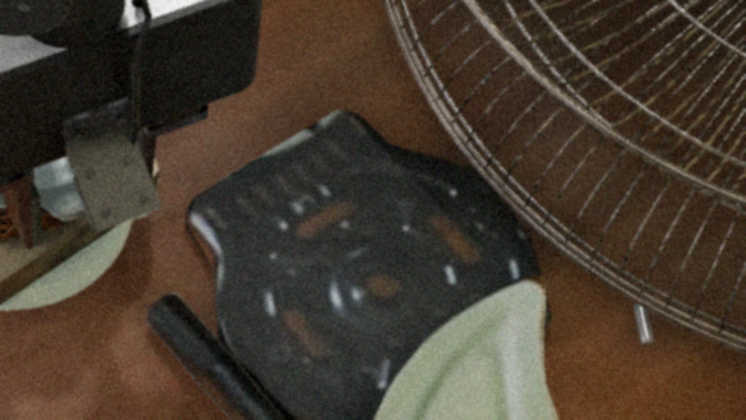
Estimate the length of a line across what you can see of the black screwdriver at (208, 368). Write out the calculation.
Physical size: about 1.9 cm
Opposite edges: (195, 380), (230, 351)
Apparent size = sqrt((230 - 195)^2 + (380 - 351)^2) = 45 px
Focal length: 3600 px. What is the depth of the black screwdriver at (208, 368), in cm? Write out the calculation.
Distance = focal length * physical size / apparent size = 3600 * 1.9 / 45 = 152.0 cm
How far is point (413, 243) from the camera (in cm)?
155.1
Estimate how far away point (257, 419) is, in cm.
150.1
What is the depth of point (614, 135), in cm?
145.0
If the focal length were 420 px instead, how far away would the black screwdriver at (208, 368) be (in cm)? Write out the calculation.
Distance = focal length * physical size / apparent size = 420 * 1.9 / 45 = 17.7 cm
